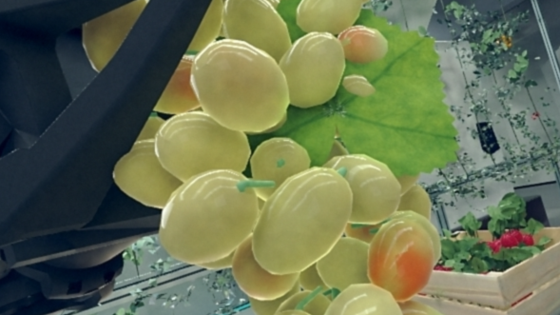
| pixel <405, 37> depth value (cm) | 11.9 |
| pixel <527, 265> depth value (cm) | 69.2 |
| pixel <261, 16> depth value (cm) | 10.6 |
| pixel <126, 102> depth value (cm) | 8.5 |
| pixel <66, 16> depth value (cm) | 10.1 |
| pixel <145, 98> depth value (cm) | 8.8 |
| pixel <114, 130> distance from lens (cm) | 8.8 |
